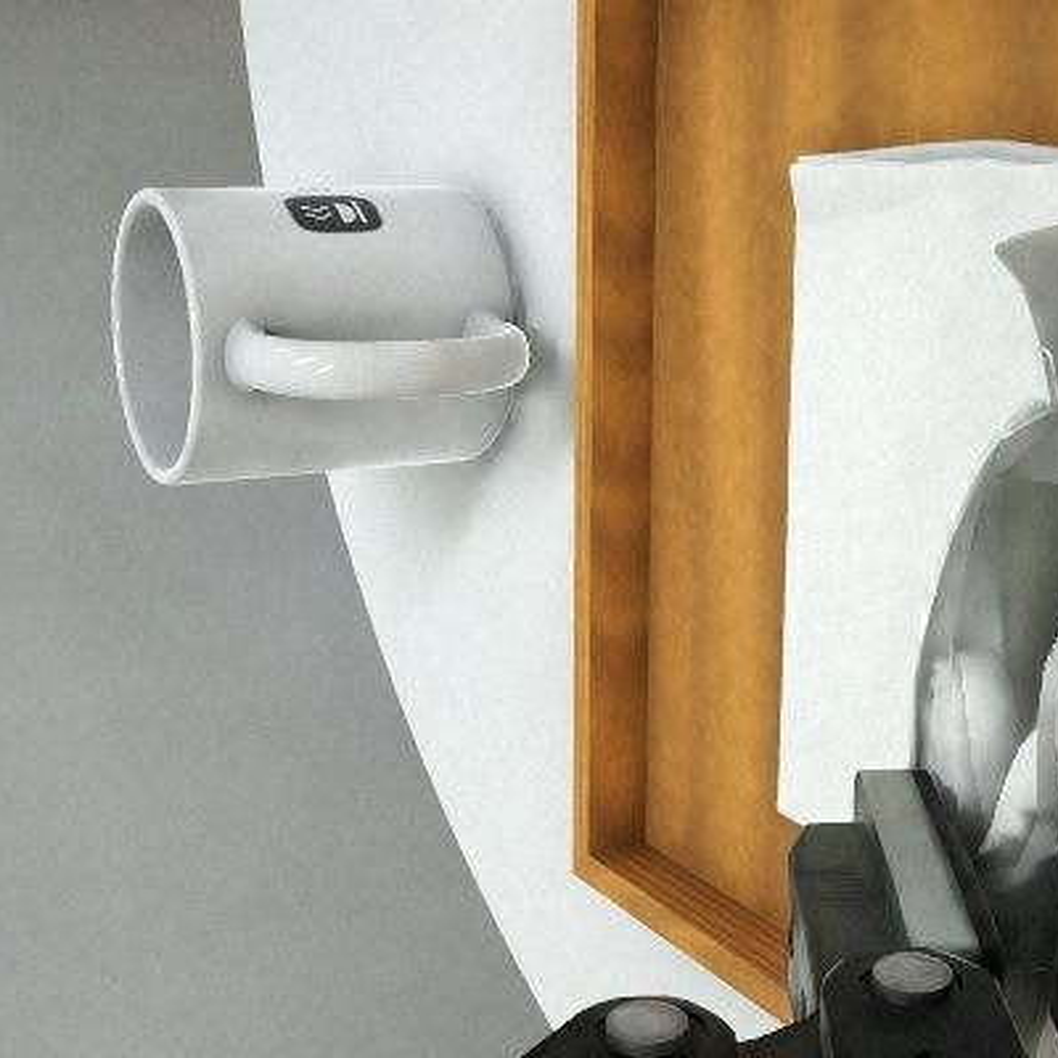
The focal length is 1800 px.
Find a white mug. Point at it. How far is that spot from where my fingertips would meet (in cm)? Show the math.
Where the fingertips would meet: pixel (977, 866), depth ≈ 16.7 cm
White mug: pixel (331, 279), depth ≈ 48.2 cm
Forward = object depth − fingertip depth = 48.2 − 16.7 = 31.5 cm
Right of the fingertips ≈ -10.1 cm
Down from the fingertips ≈ -9.8 cm
Straight-line distance = √(forward² + right² + down²) = √(31.5² + (-10.1)² + (-9.8)²) = 34.5 cm
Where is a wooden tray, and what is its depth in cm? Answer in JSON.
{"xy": [733, 929], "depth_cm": 41.0}
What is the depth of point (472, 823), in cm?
57.4
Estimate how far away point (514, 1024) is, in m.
0.82
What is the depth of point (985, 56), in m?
0.33
